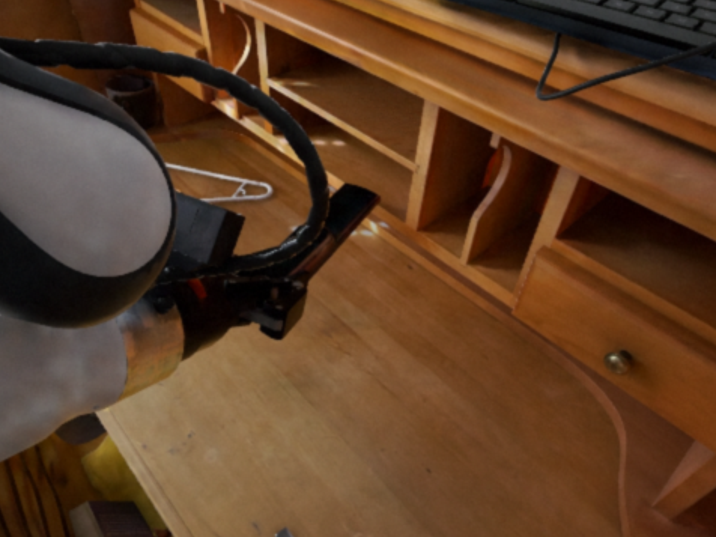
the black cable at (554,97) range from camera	27 cm
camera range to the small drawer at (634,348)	42 cm
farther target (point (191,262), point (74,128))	point (191,262)
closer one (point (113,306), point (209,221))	point (113,306)
